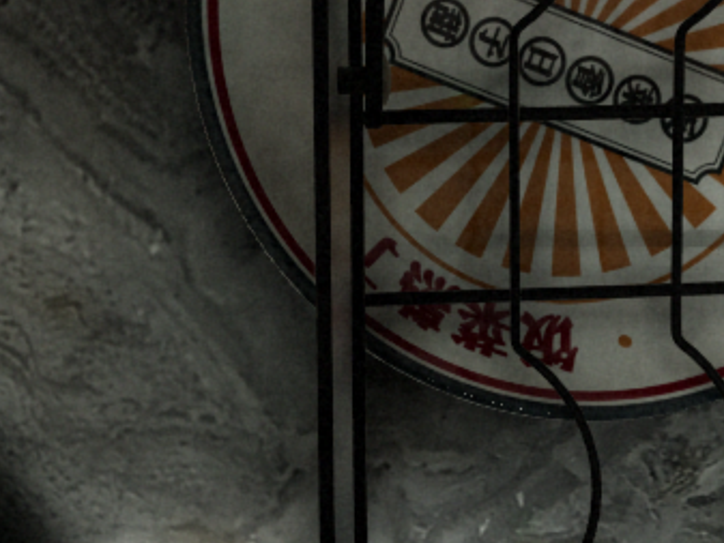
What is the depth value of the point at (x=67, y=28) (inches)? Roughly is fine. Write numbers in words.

Six inches

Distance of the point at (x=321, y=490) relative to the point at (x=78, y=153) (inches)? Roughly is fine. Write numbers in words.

Five inches

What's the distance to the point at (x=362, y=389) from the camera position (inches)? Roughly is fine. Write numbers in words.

Four inches

